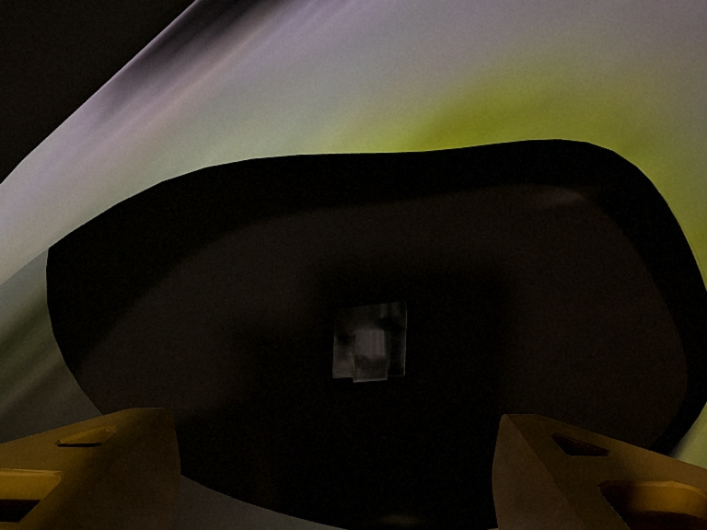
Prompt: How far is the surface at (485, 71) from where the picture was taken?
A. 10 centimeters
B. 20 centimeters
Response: A

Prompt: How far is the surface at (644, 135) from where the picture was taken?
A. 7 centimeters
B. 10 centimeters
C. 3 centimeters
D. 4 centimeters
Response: B

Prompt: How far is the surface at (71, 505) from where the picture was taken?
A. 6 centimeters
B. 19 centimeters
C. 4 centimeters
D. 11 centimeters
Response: A

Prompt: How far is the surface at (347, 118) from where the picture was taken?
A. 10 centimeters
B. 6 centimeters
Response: A

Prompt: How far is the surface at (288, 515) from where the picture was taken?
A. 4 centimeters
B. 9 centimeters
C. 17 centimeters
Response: C

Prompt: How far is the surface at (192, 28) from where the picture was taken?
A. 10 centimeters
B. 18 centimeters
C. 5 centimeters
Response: A

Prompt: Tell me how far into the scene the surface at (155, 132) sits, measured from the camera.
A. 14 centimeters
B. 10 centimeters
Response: B

